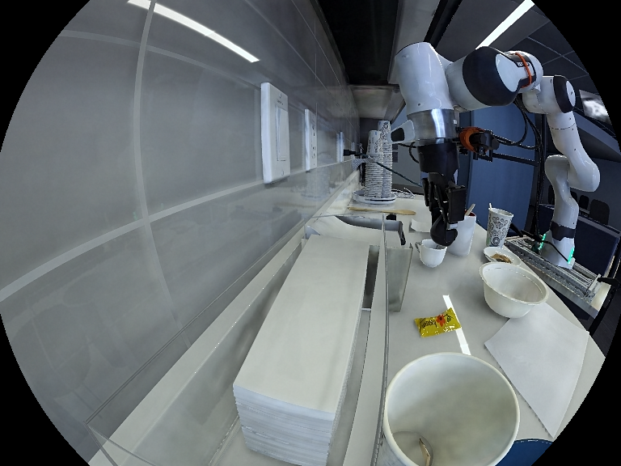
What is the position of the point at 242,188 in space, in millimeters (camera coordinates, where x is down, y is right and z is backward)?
(-42, -64, -198)

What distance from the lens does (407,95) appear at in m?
0.292

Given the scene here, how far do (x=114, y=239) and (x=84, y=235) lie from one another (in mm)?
18

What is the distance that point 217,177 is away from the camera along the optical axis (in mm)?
162

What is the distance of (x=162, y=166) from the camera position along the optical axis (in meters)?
0.108

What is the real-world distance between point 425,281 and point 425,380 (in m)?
0.315

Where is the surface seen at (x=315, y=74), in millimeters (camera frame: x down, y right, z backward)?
(-342, 11, -390)

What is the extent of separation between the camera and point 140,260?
0.098 m

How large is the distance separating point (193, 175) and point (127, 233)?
6.3 centimetres

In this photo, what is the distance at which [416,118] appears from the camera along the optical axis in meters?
0.292

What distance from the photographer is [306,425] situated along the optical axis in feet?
0.265

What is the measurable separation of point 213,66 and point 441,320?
0.405m

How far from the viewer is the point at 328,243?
0.872ft

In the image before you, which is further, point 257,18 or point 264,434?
point 257,18

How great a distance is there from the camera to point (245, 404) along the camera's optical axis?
86mm

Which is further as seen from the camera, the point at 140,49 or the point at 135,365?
the point at 135,365
